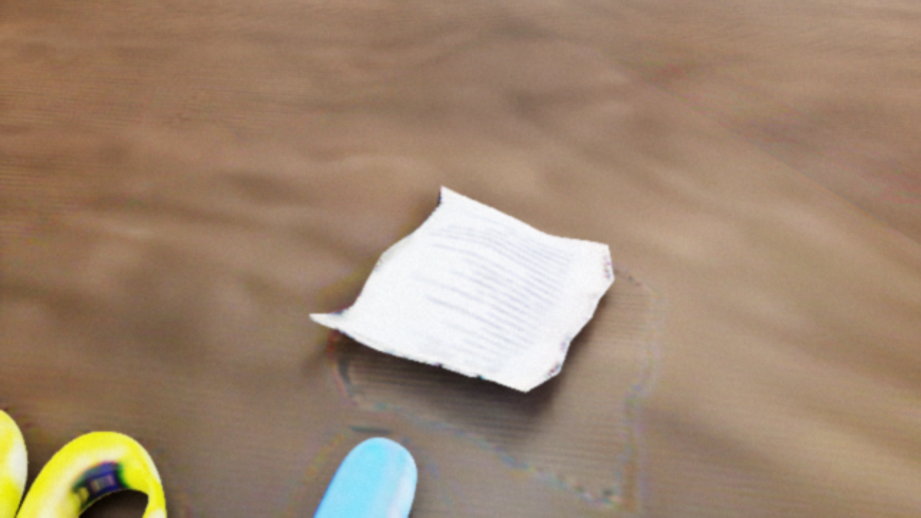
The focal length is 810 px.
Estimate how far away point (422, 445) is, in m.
0.139
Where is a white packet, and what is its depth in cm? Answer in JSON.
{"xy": [492, 262], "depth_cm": 16.1}
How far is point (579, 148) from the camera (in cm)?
19.7
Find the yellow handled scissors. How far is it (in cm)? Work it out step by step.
Pixel: (89, 455)
Opposite edges: (91, 433), (91, 503)
Apparent size = 503 − 433 = 70 px
Real size ≈ 1.1 cm
Depth = focal length × real size ÷ apparent size = 810 × 1.1 ÷ 70 = 12.7 cm
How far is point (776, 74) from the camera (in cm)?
22.2
